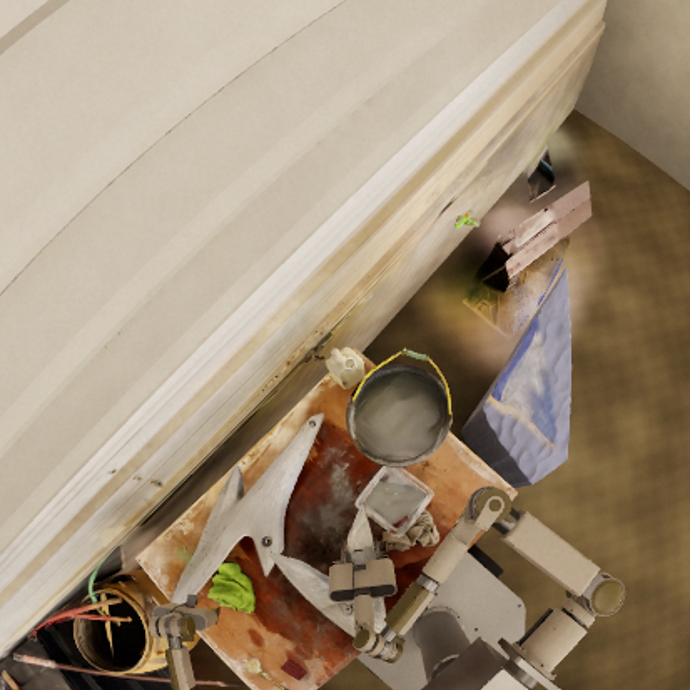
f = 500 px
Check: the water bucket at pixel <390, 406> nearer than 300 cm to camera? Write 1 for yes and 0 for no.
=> 1
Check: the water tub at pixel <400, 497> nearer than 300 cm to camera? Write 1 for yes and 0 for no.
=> 1
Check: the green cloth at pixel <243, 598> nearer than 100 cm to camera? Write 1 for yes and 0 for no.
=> 0
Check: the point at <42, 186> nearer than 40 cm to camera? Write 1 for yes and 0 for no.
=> 0
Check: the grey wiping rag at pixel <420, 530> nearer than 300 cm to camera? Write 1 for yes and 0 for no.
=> 1
